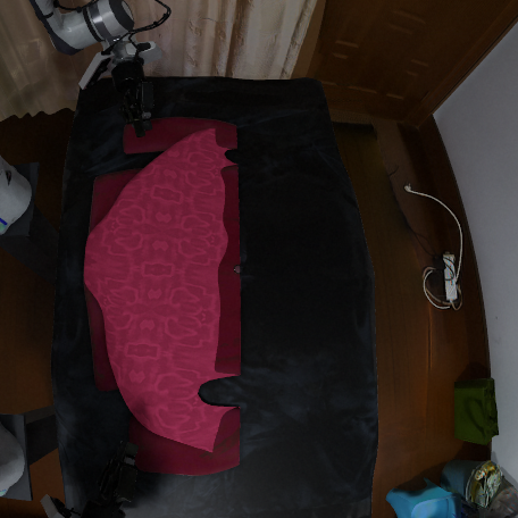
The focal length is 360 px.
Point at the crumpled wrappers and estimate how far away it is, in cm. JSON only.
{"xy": [479, 486], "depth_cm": 116.4}
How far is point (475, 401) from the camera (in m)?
1.37
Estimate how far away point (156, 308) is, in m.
0.75
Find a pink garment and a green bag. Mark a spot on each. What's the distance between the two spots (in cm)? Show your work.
Pink garment: pixel (183, 268), depth ~ 77.6 cm
Green bag: pixel (473, 428), depth ~ 136.2 cm
Gap in the image plane ~ 152.2 cm
Depth gap = 136.2 - 77.6 = 58.6 cm
Distance = sqrt(gap in the image plane**2 + depth gap**2) = sqrt(152.2**2 + 58.6**2) = 163.1 cm
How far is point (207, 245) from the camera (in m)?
0.79
